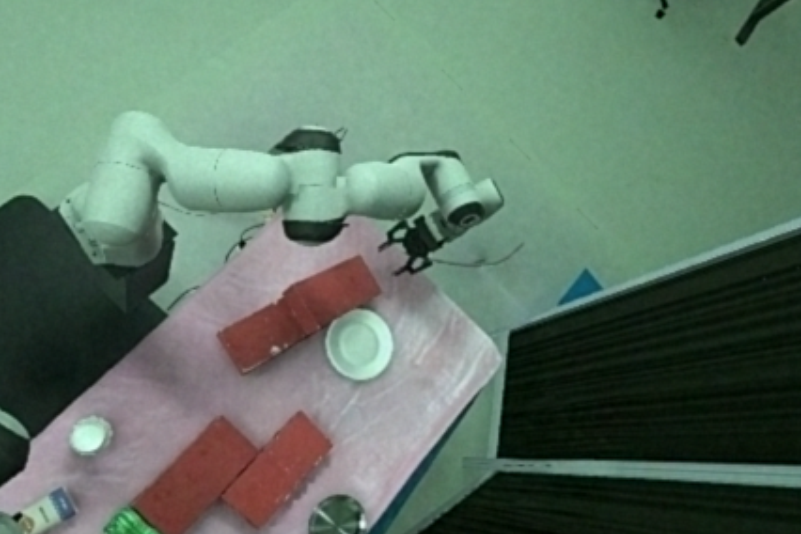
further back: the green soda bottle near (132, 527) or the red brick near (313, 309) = the red brick
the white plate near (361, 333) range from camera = 1.5 meters
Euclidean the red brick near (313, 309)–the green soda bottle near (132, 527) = 0.6 meters
